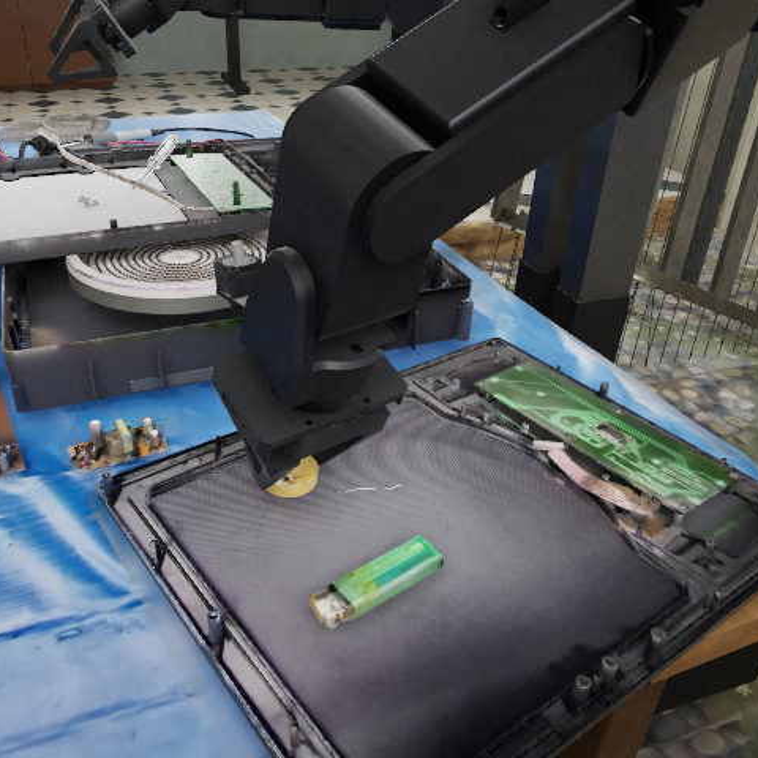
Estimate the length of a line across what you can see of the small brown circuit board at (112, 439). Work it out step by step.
True size ≈ 6.6 cm
Endpoints: (68, 452), (157, 427)
Size in the image = sqrt((157 - 68)^2 + (452 - 427)^2) = 92 px
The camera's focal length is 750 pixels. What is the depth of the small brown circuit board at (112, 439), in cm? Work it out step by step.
Depth = focal length * true size / size in the image = 750 * 6.6 / 92 = 53.8 cm
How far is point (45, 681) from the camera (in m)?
0.393
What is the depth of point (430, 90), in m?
0.316
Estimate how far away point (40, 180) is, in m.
0.864
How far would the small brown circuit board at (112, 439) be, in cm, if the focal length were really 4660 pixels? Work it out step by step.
Depth = focal length * true size / size in the image = 4660 * 6.6 / 92 = 334.3 cm
